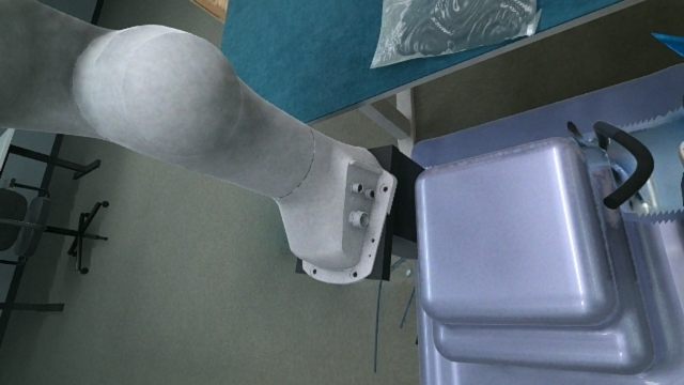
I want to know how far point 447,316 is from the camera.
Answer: 44.4 cm
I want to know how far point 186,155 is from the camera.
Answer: 29.8 cm
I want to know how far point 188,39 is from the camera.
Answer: 27.6 cm
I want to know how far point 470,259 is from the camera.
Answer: 43.6 cm
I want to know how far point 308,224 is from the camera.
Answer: 50.7 cm
